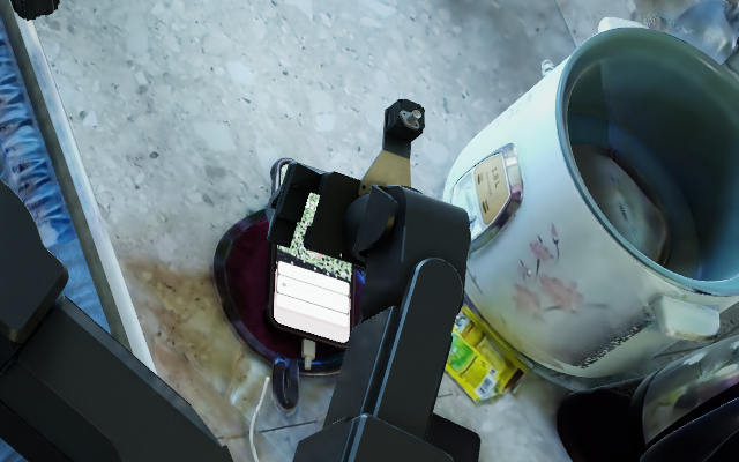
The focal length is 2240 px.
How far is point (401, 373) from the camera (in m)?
1.630
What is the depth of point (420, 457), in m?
1.588
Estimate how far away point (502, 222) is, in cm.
189.3
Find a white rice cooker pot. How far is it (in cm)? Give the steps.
Position in the image: (546, 248)
Endpoints: (485, 127), (648, 360)
Span in the image = sqrt((648 - 485)^2 + (360 - 127)^2) = 284 px
True span: about 24.7 cm
Depth = focal length * true span / span in the image = 2240 * 24.7 / 284 = 194.8 cm
